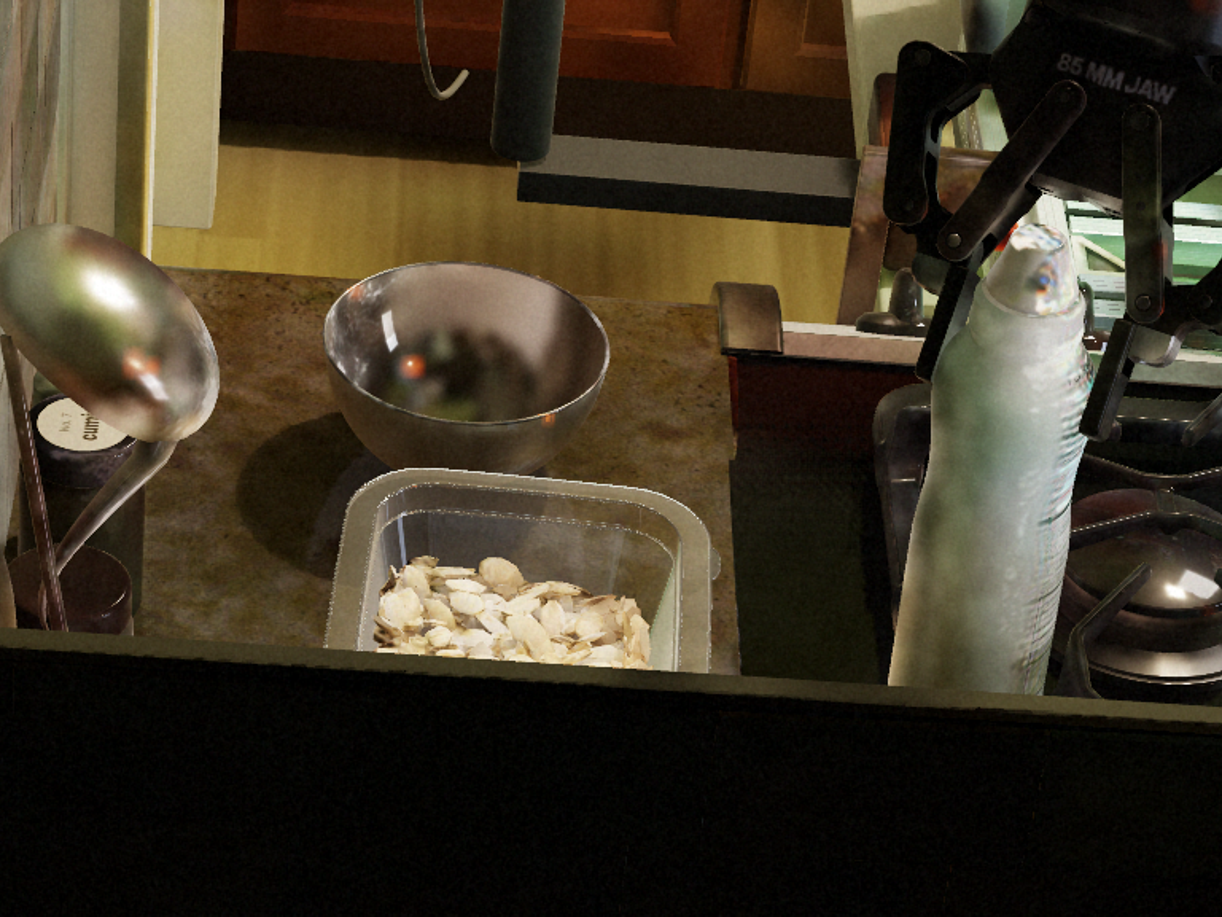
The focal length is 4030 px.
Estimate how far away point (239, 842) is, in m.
1.178
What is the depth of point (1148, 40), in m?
1.269
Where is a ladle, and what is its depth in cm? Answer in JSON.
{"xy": [102, 344], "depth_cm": 126.3}
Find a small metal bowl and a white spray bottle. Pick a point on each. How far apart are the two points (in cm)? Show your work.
Small metal bowl: pixel (459, 347), depth ≈ 176.0 cm
White spray bottle: pixel (971, 524), depth ≈ 128.9 cm
Difference across the image ≈ 20.9 cm
Depth difference = 176.0 − 128.9 = 47.1 cm
Distance = √(difference across the image² + depth difference²) = √(20.9² + 47.1²) = 51.5 cm
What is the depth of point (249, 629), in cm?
162.3
